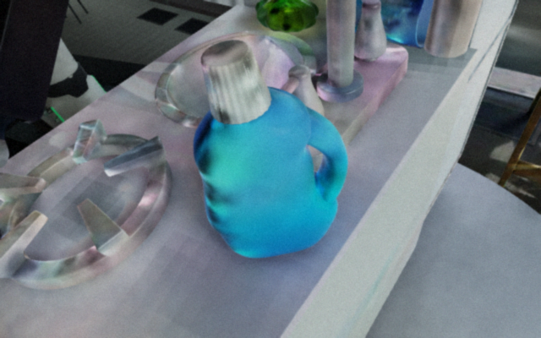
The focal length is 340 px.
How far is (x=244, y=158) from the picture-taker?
0.443 feet

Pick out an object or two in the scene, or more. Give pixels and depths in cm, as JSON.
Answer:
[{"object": "blue dish soap bottle", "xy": [241, 182], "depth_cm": 14.3}]

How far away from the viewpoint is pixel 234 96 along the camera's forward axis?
0.398ft

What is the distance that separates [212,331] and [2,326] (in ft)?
0.439

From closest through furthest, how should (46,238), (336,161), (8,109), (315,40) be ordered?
(8,109) → (336,161) → (46,238) → (315,40)

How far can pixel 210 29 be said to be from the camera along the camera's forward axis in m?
0.418

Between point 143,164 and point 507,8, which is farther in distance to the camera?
point 507,8

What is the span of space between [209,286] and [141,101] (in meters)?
0.218

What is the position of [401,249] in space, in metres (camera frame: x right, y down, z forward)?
(0.175, 0.107, 0.446)

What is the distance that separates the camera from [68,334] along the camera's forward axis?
193 millimetres

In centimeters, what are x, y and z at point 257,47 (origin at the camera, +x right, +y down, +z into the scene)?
(-1.5, -14.3, 39.5)

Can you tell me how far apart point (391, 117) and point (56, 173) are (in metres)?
0.279

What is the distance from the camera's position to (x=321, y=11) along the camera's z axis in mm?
379

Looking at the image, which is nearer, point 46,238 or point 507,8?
point 46,238

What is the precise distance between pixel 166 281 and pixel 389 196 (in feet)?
0.548

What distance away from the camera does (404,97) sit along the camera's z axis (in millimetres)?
276

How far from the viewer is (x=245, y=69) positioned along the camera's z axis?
0.117 meters

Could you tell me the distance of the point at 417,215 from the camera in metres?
0.433
